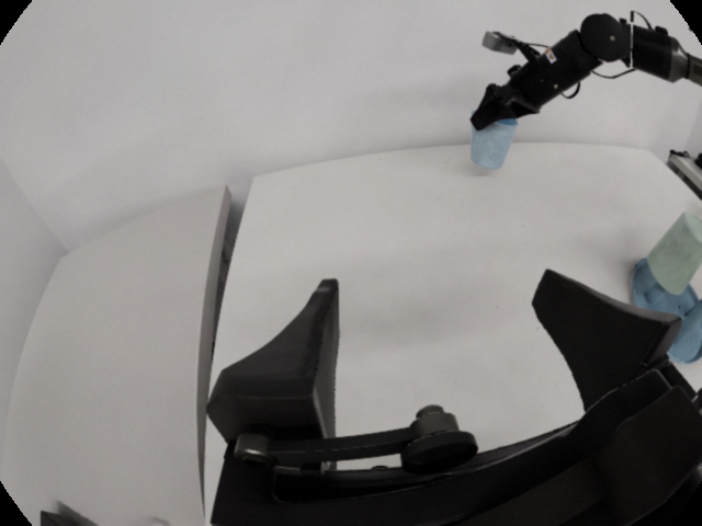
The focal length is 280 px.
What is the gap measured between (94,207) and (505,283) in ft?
2.891

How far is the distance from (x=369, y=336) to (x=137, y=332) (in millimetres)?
338

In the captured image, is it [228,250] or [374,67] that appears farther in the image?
[228,250]

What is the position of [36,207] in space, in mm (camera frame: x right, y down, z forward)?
(-917, -162, 450)

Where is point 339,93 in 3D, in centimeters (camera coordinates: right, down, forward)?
(-2.0, -29.4, 43.5)

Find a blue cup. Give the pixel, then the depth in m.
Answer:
(494, 157), 0.373 m

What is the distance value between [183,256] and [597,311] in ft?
1.651

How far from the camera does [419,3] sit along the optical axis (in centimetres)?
31.4

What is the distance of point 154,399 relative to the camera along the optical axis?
262 millimetres

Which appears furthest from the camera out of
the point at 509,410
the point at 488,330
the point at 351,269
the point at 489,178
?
the point at 489,178

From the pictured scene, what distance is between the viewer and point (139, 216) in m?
0.563

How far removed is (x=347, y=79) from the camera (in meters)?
0.416

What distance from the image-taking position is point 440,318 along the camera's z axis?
0.951ft

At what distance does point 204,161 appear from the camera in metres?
0.496

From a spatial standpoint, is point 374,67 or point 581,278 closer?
point 581,278

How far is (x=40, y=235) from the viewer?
0.475m

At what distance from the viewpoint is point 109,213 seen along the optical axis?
1.754 ft

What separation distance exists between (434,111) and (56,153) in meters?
0.859
